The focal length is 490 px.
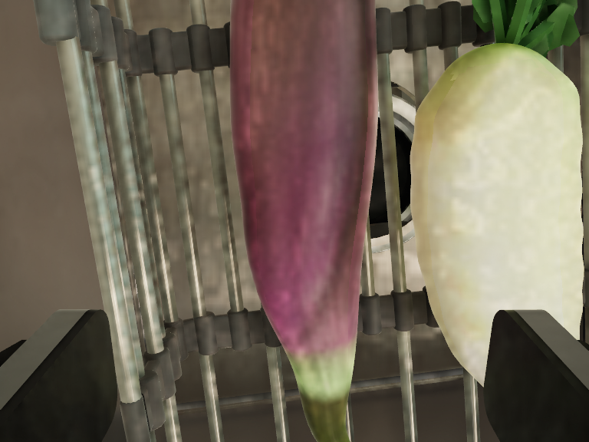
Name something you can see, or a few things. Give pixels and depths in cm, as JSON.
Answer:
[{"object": "purple eggplant", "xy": [319, 64], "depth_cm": 14.3}, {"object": "metal drying rack", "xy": [92, 37], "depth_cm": 13.3}]

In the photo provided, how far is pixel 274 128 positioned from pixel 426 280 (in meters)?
0.08

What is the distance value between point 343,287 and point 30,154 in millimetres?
144

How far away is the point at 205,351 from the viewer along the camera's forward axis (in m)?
0.20

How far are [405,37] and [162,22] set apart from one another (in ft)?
0.59

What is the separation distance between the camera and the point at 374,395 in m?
0.34

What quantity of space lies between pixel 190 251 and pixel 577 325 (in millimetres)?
142

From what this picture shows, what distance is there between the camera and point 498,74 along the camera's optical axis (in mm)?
148

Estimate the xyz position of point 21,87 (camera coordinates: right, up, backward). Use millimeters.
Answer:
(-114, 56, -203)

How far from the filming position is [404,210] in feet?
1.12

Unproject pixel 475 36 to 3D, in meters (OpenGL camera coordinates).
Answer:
(0.071, 0.072, -0.190)

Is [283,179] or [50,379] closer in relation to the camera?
[50,379]

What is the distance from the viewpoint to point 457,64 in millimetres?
160

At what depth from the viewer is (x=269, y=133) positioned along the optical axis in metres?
0.15

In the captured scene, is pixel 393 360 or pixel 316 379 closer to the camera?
pixel 316 379

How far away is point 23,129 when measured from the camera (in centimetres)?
20.1

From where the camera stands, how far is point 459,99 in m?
0.15

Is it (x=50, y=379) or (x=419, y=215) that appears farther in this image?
(x=419, y=215)
